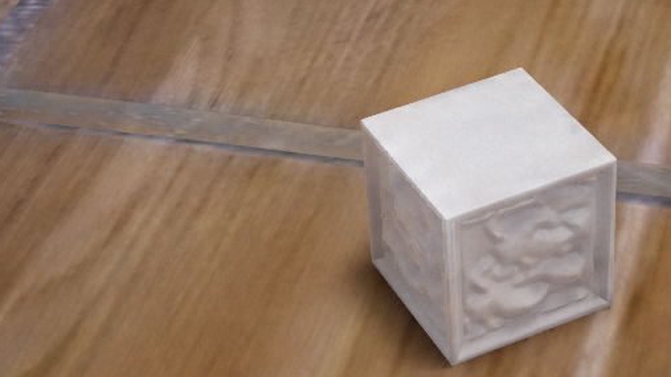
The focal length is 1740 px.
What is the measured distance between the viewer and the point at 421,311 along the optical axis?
1.636 ft

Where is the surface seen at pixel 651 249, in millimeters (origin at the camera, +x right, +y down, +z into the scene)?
(94, 18, 518)

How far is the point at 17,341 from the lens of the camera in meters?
0.507

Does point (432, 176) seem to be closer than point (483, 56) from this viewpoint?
Yes

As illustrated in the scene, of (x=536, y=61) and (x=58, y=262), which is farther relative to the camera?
(x=536, y=61)

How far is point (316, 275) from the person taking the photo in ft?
1.707

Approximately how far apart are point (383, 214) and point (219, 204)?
0.226 feet

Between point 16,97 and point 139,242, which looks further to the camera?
point 16,97

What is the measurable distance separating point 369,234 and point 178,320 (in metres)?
0.062

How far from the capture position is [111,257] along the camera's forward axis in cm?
53.5

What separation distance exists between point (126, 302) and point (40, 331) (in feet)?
0.088

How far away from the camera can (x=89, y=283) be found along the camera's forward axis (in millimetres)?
525

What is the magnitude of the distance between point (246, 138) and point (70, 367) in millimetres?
116

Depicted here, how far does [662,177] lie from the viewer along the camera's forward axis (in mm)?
545

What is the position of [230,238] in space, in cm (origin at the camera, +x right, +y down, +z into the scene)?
(-3.2, 1.6, 53.7)

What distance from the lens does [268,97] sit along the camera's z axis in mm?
598

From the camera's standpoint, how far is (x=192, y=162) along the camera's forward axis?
0.571 metres

